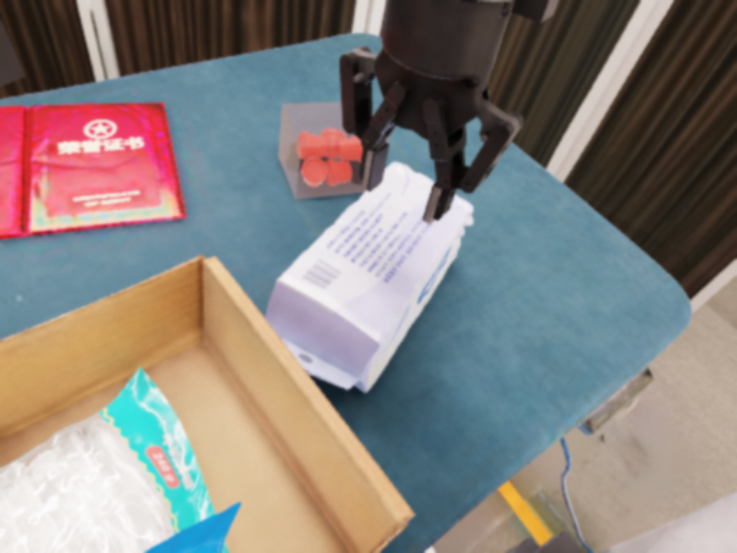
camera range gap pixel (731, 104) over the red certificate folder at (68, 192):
530 mm.
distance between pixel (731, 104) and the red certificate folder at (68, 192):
1249 mm.
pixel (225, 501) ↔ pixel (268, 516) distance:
36 mm.
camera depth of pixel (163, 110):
694 mm.
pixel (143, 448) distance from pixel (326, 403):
145 mm.
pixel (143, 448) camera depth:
388 mm.
